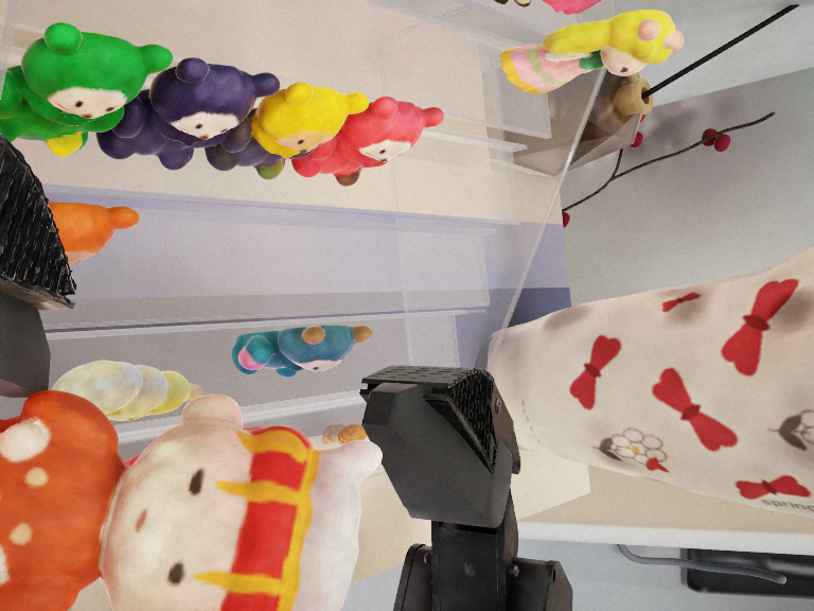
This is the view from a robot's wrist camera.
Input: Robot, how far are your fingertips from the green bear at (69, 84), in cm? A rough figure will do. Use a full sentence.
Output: The gap from the gripper tips to the green bear at (69, 84) is around 12 centimetres.
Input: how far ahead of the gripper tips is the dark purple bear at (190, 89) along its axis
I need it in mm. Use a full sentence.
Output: Only counting the approach direction, the dark purple bear at (190, 89) is forward of the fingertip plane by 74 millimetres.
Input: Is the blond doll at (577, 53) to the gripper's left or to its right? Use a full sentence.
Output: The blond doll at (577, 53) is positioned to the gripper's right.
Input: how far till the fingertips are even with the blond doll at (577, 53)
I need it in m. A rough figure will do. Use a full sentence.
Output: The blond doll at (577, 53) lies ahead of the gripper tips, along the gripper axis, by 0.22 metres.
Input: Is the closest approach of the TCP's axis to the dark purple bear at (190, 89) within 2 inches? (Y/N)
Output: N.
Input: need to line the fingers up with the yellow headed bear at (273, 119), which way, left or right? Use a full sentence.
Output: In this image, the yellow headed bear at (273, 119) sits on the gripper's right.
